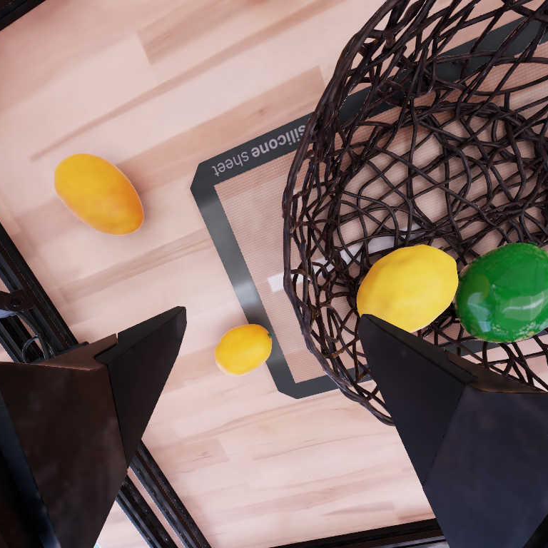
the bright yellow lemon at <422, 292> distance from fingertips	14.5 cm
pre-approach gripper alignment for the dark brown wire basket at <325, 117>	2.8 cm to the right, 9.3 cm up
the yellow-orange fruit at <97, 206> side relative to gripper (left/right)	Left
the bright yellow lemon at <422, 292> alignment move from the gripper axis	12.0 cm to the right, 1.8 cm down
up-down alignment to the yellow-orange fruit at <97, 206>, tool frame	4.4 cm up
